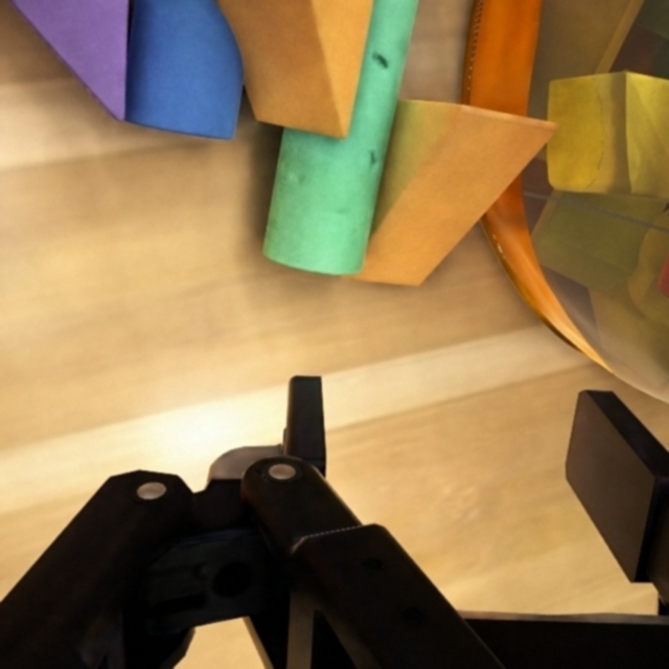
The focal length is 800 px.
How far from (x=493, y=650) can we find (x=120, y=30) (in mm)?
212

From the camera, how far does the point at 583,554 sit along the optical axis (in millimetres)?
436

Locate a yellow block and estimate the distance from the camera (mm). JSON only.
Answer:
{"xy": [575, 141], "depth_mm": 273}

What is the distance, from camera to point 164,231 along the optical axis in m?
0.301

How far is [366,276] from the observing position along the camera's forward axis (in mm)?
331

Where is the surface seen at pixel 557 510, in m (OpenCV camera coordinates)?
(0.117, 0.093, 0.419)

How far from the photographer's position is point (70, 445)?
31.5cm

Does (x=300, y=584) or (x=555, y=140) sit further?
(x=555, y=140)

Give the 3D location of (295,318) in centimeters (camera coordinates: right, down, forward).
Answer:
(-1.6, -0.7, 33.1)

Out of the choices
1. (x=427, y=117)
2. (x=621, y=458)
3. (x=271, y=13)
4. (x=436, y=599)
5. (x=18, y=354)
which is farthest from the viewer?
(x=18, y=354)

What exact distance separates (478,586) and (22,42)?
0.328m

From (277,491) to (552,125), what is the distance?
0.190m

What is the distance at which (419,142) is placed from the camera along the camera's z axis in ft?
0.891

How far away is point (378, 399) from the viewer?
35.8 centimetres

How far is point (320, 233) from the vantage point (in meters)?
0.283

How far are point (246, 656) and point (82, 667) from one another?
0.322m

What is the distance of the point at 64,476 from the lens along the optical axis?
318 mm

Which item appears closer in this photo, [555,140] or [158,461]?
[555,140]
